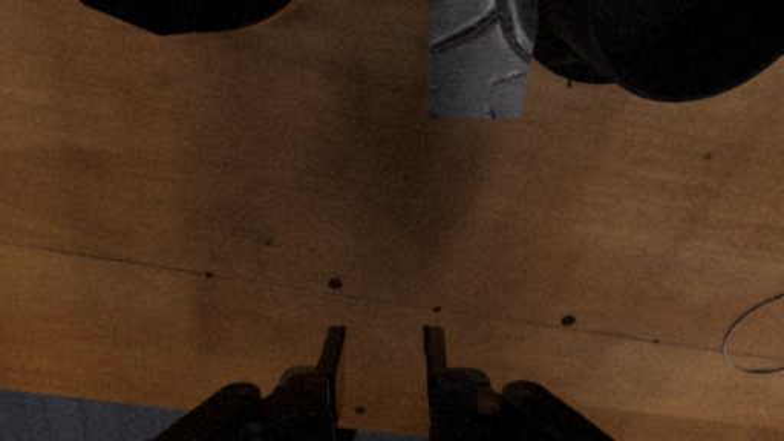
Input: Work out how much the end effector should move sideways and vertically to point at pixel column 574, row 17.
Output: Shift 0.068 meters right and 0.122 meters up.
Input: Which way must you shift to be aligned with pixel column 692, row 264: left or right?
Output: It's right for pixel column 692, row 264.
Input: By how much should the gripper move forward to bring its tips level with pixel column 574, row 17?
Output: 0.014 meters in the pointing direction.
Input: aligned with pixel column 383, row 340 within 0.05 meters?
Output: No
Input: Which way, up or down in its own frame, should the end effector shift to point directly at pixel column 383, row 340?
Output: Move down.
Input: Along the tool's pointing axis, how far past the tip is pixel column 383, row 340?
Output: About 0.140 meters, forward only.
